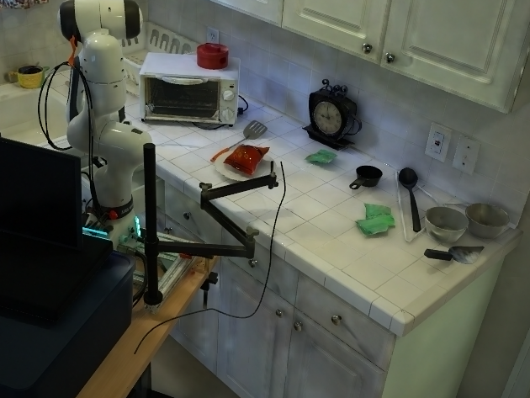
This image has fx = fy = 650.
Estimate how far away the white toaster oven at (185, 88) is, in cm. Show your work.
Real size ~ 37.0 cm
Endpoints: (138, 86), (238, 92)
Size in pixels = sqrt((238 - 138)**2 + (92 - 86)**2) = 100 px
Distance = focal length * real size / size in pixels = 650 * 37.0 / 100 = 240.5 cm
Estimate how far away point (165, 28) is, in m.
3.00
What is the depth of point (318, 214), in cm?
203.9
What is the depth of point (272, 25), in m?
2.49
